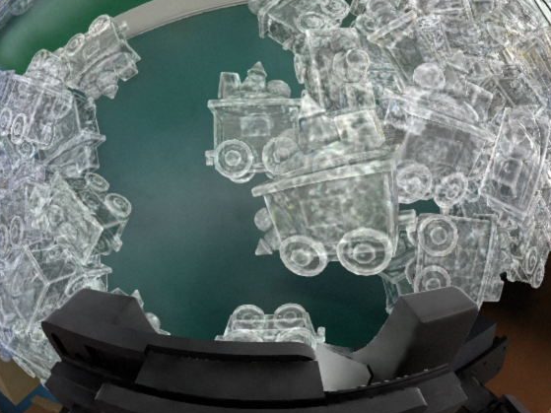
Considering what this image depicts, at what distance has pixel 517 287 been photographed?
11.49 inches

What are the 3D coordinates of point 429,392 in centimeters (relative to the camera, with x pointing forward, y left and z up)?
(2.7, -2.7, -3.3)

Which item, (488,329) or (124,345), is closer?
(124,345)

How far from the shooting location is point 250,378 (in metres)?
0.030

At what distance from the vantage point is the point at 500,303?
1.104ft

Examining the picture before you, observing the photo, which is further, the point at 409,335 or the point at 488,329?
the point at 488,329

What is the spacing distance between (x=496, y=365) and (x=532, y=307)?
0.704ft

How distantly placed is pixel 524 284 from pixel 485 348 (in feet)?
0.822

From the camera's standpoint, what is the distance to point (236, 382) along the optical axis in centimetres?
2.9

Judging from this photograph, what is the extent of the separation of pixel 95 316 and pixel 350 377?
8.2 centimetres

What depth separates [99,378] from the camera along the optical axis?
0.097ft

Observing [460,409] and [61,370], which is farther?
[460,409]

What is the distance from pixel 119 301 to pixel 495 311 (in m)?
0.647

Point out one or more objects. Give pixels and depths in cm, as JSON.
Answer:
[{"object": "clear toy car", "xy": [316, 198], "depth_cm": 9.2}, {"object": "wagon", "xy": [66, 205], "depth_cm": 10.4}]

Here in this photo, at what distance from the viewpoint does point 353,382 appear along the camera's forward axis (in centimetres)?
6.6

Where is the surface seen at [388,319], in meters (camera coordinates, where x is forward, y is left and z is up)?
(0.052, -0.028, -0.028)

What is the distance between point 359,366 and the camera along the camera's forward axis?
0.064 meters

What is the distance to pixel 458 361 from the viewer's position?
0.178m
